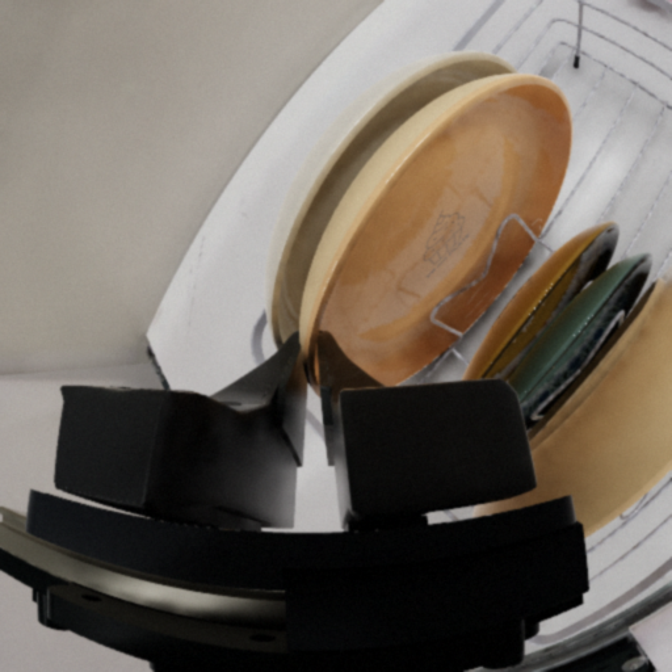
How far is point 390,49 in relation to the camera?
0.284m

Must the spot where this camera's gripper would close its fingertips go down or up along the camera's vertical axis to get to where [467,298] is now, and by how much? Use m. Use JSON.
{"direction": "up", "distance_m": 0.025}

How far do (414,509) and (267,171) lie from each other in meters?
0.420

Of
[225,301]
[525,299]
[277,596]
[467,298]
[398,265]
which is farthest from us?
[225,301]

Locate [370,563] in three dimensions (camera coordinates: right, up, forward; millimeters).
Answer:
(3, -18, 22)

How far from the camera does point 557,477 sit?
7.4 centimetres

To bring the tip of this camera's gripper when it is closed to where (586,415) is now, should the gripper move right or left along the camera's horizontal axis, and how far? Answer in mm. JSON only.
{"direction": "right", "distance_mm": 81}

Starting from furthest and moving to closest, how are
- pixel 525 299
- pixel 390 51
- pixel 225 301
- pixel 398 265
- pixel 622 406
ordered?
1. pixel 225 301
2. pixel 390 51
3. pixel 398 265
4. pixel 525 299
5. pixel 622 406

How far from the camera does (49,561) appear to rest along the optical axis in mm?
25

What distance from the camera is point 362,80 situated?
0.304 meters

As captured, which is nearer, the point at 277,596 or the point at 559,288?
the point at 277,596

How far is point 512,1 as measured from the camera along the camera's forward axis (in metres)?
0.203

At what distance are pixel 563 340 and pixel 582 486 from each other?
5.9cm

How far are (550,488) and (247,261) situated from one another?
382mm

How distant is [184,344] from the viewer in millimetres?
465

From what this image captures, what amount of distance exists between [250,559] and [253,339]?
20.9cm

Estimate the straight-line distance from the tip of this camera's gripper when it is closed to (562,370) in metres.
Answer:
0.189

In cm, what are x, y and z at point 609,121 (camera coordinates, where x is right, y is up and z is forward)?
(23.9, 18.7, 18.3)

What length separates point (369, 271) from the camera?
0.144 metres

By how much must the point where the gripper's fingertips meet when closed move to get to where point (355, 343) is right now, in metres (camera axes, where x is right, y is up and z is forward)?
(0.021, -0.007, 0.050)

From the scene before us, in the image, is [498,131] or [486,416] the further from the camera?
[498,131]

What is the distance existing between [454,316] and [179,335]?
15.65 inches

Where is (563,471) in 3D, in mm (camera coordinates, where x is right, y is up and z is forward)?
(62, -37, 72)

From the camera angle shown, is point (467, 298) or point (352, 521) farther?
point (467, 298)

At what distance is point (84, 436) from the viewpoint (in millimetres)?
28

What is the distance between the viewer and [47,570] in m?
0.024

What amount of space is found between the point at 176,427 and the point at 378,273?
0.422ft
